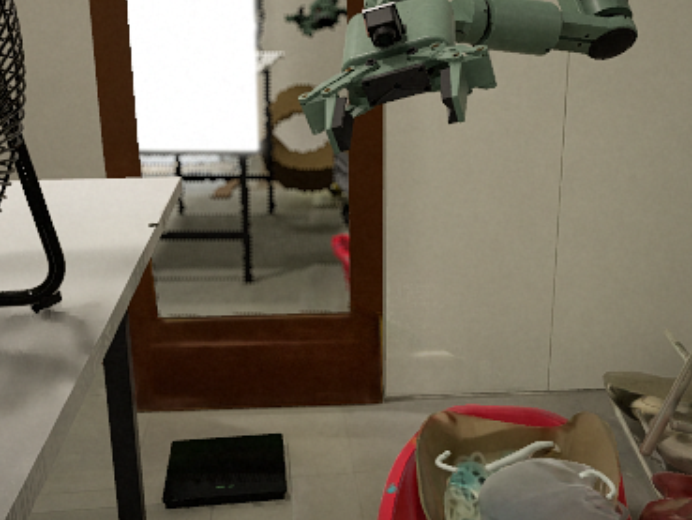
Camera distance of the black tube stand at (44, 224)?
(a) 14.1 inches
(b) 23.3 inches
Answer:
(b) 23.3 inches
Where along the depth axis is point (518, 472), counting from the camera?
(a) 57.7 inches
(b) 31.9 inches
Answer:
(a) 57.7 inches
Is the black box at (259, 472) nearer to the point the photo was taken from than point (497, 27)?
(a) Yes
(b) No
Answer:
(b) No
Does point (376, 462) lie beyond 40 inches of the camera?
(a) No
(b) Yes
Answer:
(b) Yes
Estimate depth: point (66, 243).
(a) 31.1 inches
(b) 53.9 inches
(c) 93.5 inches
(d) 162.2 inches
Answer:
(a) 31.1 inches
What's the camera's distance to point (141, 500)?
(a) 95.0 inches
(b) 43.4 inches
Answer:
(b) 43.4 inches
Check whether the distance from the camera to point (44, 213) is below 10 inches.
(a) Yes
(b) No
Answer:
(b) No
